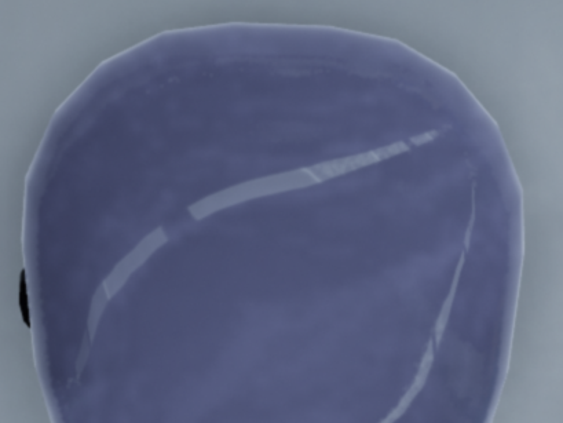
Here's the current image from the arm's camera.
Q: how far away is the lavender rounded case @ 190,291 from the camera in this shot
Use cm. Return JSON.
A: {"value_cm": 6.9}
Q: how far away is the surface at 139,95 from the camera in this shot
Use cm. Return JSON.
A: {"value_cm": 6.8}
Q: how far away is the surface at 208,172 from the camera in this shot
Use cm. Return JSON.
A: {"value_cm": 6.6}
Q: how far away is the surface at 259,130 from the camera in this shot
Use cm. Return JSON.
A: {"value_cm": 6.6}
